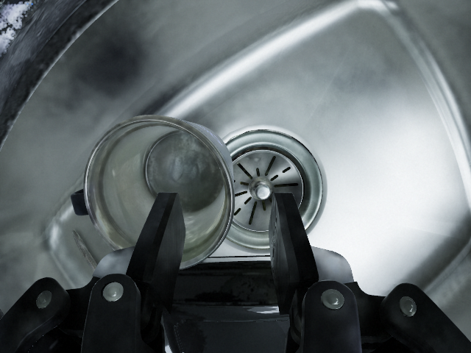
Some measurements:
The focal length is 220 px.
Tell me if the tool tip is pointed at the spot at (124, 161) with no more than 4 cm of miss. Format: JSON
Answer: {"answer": false}
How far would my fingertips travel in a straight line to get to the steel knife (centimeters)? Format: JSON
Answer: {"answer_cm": 25}
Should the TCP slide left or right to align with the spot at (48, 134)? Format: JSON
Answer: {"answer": "left"}
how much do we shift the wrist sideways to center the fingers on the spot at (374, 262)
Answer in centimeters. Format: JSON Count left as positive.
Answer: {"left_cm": -16}
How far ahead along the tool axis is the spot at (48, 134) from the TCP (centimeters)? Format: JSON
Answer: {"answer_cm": 5}
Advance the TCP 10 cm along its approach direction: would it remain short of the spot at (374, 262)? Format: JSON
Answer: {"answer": false}
